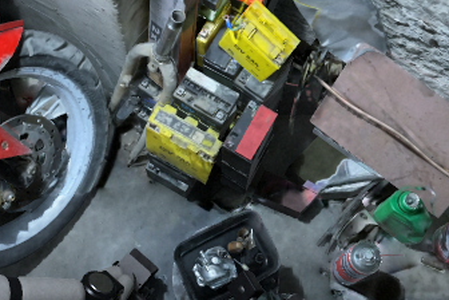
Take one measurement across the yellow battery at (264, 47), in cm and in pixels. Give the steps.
Physical size ≈ 11.4 cm
Edges: (236, 20), (282, 64)
Apparent size = √((282 - 236)² + (64 - 20)²) = 64 px
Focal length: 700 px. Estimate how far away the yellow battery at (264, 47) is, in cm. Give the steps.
Depth = focal length · physical size / apparent size = 700 · 11.4 / 64 = 124.7 cm
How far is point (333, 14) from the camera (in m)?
1.38
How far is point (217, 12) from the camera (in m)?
1.34
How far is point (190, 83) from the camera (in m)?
1.32
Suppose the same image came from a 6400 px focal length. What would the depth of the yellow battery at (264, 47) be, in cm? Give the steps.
Depth = focal length · physical size / apparent size = 6400 · 11.4 / 64 = 1140.0 cm
